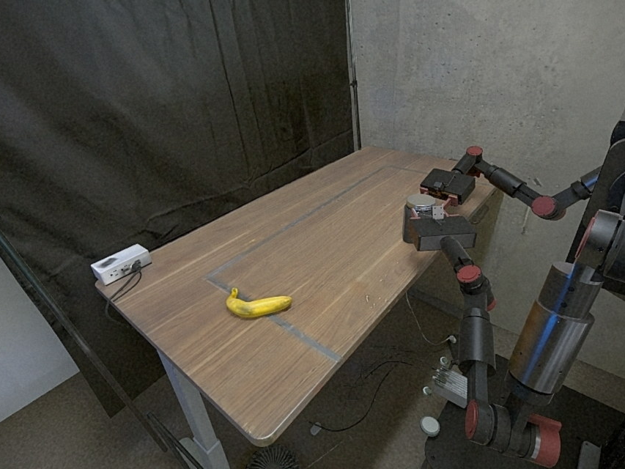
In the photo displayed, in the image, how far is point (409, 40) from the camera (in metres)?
1.556

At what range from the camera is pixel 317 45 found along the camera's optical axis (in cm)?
147.2

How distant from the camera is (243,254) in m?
1.058

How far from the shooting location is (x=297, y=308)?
0.838m

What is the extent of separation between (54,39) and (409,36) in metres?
1.358

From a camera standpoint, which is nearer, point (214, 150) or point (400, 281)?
point (400, 281)

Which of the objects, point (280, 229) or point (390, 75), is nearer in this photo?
point (280, 229)

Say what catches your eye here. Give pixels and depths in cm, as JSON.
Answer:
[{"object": "white box", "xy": [106, 267], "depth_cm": 96.0}, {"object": "banana", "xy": [237, 303], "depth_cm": 81.7}, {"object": "silver jar lid", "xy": [423, 198], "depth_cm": 101.6}]

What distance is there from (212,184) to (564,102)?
1347mm

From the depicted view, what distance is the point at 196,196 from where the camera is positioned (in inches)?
47.87

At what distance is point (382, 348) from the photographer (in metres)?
1.796

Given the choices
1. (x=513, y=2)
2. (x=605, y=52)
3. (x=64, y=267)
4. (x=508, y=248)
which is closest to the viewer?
(x=64, y=267)

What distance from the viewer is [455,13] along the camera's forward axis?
1.399m

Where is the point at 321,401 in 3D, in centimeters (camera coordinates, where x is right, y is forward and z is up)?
(4.0, 156.1, -76.0)

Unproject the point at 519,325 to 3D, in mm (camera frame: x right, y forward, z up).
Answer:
(1071, 1777, -470)

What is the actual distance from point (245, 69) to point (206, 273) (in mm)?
734

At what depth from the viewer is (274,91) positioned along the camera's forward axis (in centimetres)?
135.0

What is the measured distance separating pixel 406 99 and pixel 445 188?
2.614 ft
